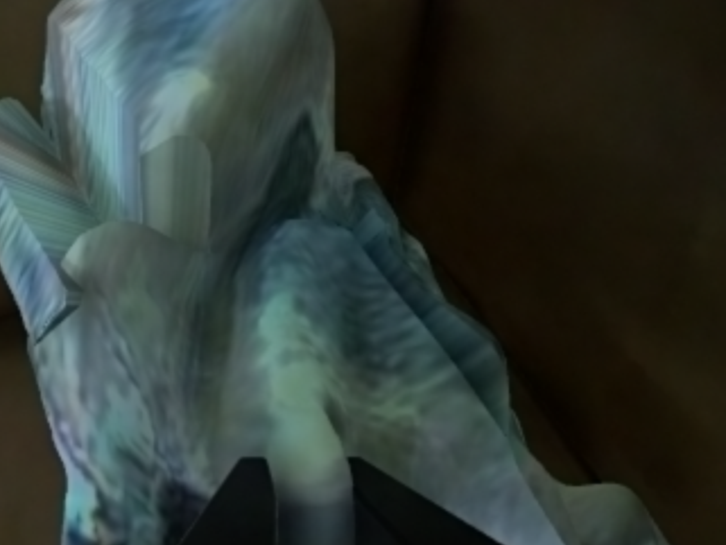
What's the range from the camera to the point at column 193, row 399? [centimeters] Return JSON. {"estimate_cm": 9.1}
What is the distance between the camera and the point at column 485, row 340? [centimeters] Return JSON. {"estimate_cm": 10.8}
Say whether the point at column 448, row 172 sits closer to the lens than the point at column 256, row 412 does. Return JSON. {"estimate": false}
How far does the camera sit from the point at column 611, row 46? [centimeters] Return JSON. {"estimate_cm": 19.7}
Measured from the camera, is the point at column 107, row 46 farther than the point at column 421, row 329? Return JSON. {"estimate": false}
